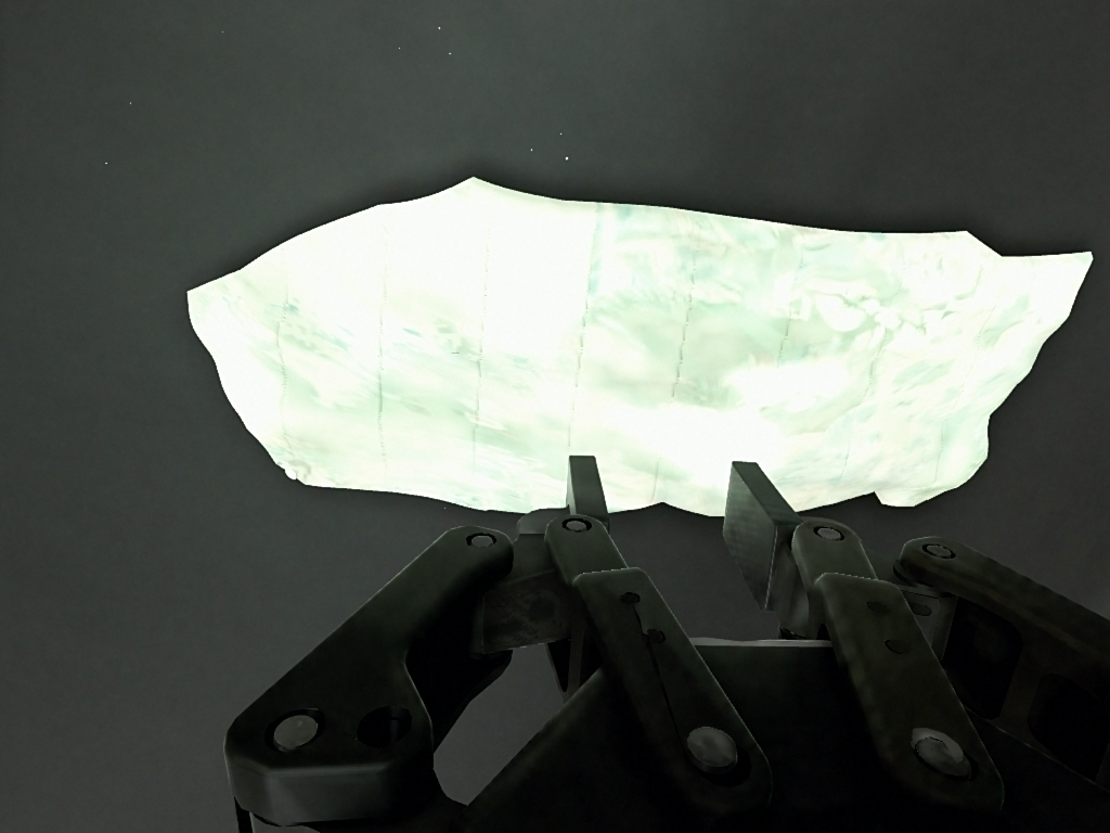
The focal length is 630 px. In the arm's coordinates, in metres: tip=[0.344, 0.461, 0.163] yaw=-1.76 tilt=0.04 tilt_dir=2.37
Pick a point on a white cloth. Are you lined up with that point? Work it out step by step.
White cloth: at (483, 270)
Spot straight below the gripper: (627, 396)
Error right in the picture ≈ -0.055 m
Error up in the picture ≈ 0.046 m
Picture right, in the arm's axes = (cos(yaw), sin(yaw)) = (cos(-1.76), sin(-1.76)) = (-0.188, -0.982)
Picture up, in the arm's axes = (-sin(yaw), cos(yaw)) = (0.982, -0.188)
Move = error right · picture right + error up · picture up = -0.055 · (-0.188, -0.982) + 0.046 · (0.982, -0.188) = (0.056, 0.045) m
Target = tip + move = (0.344, 0.461) + (0.056, 0.045) = (0.400, 0.506) m
Distance to move = √(0.056² + 0.045²) = 0.072 m
Lined up (within 0.02 m)? 0.072 ≥ 0.02, so no
